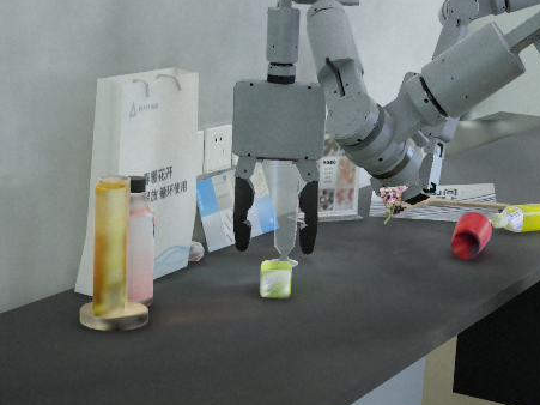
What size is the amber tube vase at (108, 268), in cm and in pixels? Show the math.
Actual size ~ 21.1 cm
Endpoints: (108, 318), (110, 182)
Apparent size = sqrt((110 - 108)**2 + (318 - 182)**2) = 136 px
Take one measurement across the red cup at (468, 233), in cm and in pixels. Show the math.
Actual size ~ 7.7 cm
Endpoints: (457, 222), (483, 248)
Apparent size = sqrt((483 - 457)**2 + (248 - 222)**2) = 37 px
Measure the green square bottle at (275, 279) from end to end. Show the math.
Actual size ~ 5.3 cm
Endpoints: (259, 278), (290, 280)
Apparent size = sqrt((290 - 259)**2 + (280 - 278)**2) = 31 px
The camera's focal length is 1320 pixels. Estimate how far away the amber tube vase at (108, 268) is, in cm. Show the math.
Distance = focal length * actual size / apparent size = 1320 * 21.1 / 136 = 204.8 cm
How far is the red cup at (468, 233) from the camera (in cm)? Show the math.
Distance = focal length * actual size / apparent size = 1320 * 7.7 / 37 = 274.7 cm
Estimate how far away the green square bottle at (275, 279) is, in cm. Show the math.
Distance = focal length * actual size / apparent size = 1320 * 5.3 / 31 = 225.7 cm
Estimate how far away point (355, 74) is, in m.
2.005
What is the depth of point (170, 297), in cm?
223.2
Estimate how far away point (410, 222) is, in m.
2.885
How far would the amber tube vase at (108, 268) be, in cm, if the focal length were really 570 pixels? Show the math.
Distance = focal length * actual size / apparent size = 570 * 21.1 / 136 = 88.4 cm
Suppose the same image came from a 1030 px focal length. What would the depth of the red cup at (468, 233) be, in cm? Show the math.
Distance = focal length * actual size / apparent size = 1030 * 7.7 / 37 = 214.4 cm
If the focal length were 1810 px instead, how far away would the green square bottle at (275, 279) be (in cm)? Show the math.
Distance = focal length * actual size / apparent size = 1810 * 5.3 / 31 = 309.5 cm
